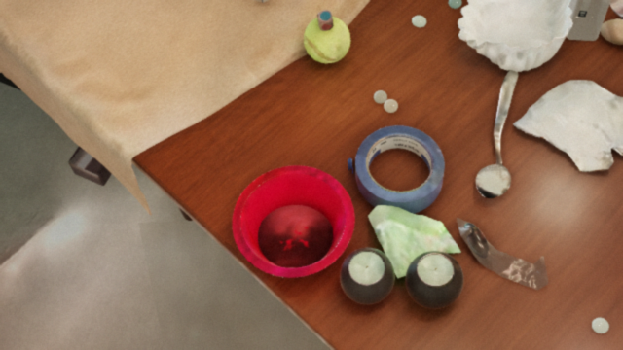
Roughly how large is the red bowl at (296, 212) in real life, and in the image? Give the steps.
Physical span ~ 14.7 cm
Opposite edges: (238, 249), (348, 194)
Apparent span = sqrt((348 - 238)**2 + (249 - 194)**2) = 123 px
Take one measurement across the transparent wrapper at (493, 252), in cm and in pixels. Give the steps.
Physical span ~ 10.9 cm
Opposite edges: (462, 238), (548, 278)
Apparent span = sqrt((548 - 462)**2 + (278 - 238)**2) = 95 px
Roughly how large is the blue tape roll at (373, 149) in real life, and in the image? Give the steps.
Physical span ~ 11.1 cm
Opposite edges: (355, 160), (443, 175)
Apparent span = sqrt((443 - 355)**2 + (175 - 160)**2) = 89 px
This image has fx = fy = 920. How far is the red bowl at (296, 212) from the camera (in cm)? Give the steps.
Distance = focal length * physical span / apparent span = 920 * 14.7 / 123 = 110.0 cm
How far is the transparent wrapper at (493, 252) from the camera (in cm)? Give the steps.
Distance = focal length * physical span / apparent span = 920 * 10.9 / 95 = 105.6 cm
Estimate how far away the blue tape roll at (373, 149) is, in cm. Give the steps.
Distance = focal length * physical span / apparent span = 920 * 11.1 / 89 = 114.7 cm
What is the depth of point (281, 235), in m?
1.12
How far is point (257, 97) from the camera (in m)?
1.23
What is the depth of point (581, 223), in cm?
112.3
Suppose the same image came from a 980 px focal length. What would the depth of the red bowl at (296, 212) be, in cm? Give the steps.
Distance = focal length * physical span / apparent span = 980 * 14.7 / 123 = 117.1 cm
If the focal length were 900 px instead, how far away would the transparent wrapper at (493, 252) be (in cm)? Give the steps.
Distance = focal length * physical span / apparent span = 900 * 10.9 / 95 = 103.3 cm
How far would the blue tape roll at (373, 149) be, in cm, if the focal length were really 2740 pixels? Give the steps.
Distance = focal length * physical span / apparent span = 2740 * 11.1 / 89 = 341.7 cm
